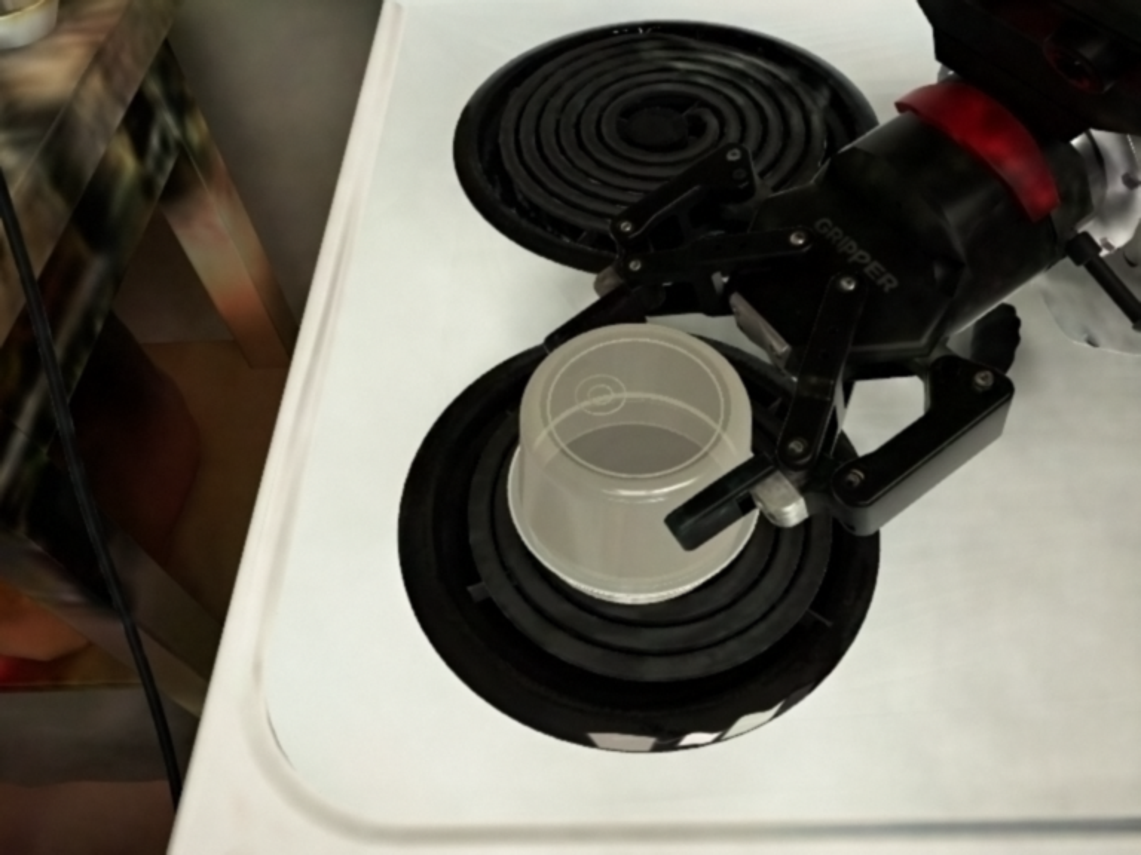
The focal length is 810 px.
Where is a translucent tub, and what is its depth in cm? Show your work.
Location: (611, 454)
Edges: (619, 323), (640, 604)
Apparent size = sqrt((640 - 619)^2 + (604 - 323)^2) = 282 px
Actual size: about 9.8 cm
Depth = focal length * actual size / apparent size = 810 * 9.8 / 282 = 28.1 cm
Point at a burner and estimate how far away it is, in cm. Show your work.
Location: (615, 61)
Edges: (506, 169), (802, 84)
Apparent size = sqrt((802 - 506)^2 + (169 - 84)^2) = 308 px
Actual size: about 18.3 cm
Depth = focal length * actual size / apparent size = 810 * 18.3 / 308 = 48.1 cm
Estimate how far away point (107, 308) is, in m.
0.556
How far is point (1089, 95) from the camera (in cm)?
21.6
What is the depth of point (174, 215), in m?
0.719
